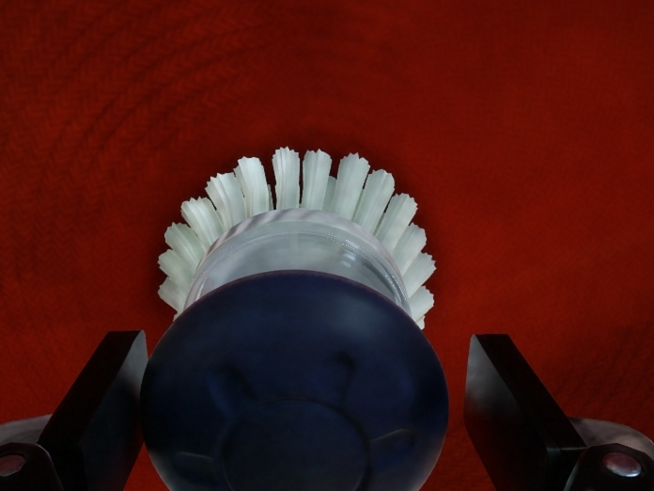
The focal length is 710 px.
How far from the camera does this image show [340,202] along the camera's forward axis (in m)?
0.17

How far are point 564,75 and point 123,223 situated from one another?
120 millimetres

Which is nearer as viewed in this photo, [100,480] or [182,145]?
[100,480]

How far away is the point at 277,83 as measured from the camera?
0.18m

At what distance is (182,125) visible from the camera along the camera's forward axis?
0.595 ft

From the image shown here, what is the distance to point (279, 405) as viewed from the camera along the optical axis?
0.12m

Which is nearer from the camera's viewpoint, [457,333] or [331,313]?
[331,313]

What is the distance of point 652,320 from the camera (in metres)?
0.20

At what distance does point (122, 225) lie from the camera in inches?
7.51

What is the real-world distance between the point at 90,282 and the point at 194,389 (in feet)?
0.29

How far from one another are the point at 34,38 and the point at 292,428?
0.12 meters

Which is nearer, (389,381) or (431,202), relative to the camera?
(389,381)

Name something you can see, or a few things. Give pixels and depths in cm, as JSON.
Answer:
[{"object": "dish brush", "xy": [329, 416], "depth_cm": 11.9}]

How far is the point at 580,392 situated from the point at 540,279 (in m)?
0.04

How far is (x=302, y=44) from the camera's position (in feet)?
0.57

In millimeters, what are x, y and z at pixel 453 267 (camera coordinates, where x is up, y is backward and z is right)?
(-6, -198, 35)

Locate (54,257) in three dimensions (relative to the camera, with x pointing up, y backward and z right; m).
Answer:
(-0.003, -0.194, -0.075)

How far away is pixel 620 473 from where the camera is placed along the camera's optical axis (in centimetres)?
9.7
